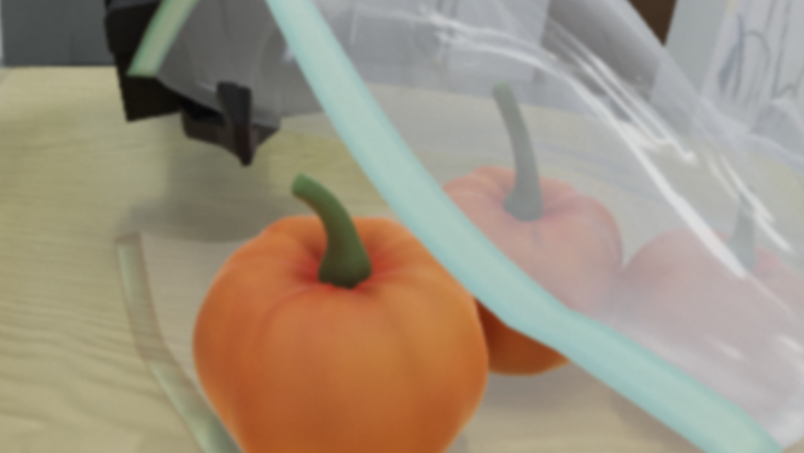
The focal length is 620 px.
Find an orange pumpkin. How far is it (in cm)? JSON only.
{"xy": [305, 385], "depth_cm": 13.5}
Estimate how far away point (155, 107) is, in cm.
26.9
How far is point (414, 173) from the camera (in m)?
0.07
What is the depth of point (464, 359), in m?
0.15
